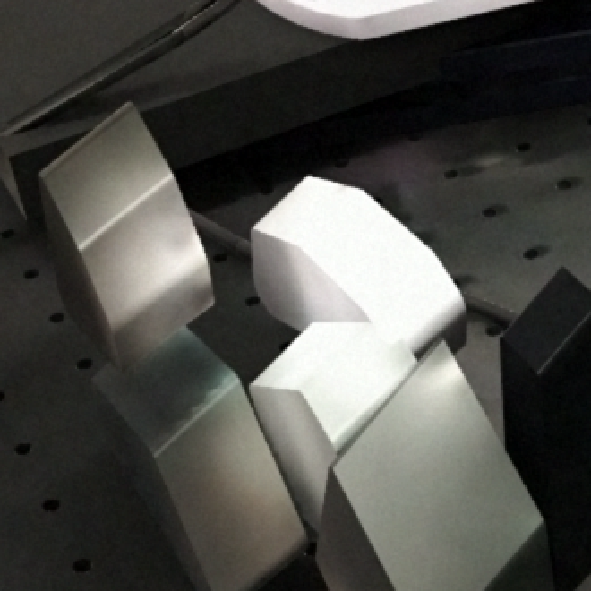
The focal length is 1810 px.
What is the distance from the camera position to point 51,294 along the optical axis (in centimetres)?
63.3

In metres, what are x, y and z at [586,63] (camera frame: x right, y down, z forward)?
(0.109, -0.087, 0.679)

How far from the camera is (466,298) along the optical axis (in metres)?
0.59

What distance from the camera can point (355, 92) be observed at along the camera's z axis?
0.66 metres

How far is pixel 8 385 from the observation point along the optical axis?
0.59 m

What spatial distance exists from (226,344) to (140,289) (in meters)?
0.14

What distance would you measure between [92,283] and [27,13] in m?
0.27

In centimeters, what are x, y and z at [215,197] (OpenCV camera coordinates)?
(-2.9, -3.5, 66.6)

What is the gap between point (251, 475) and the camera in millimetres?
476

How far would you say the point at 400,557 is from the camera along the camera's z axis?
0.40 meters

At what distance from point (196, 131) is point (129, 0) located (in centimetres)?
8.0

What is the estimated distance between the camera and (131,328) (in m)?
0.46

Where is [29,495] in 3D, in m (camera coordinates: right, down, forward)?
(-0.080, 0.060, 0.549)

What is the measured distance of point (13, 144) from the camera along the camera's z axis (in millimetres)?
621

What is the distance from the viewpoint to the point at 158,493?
493mm
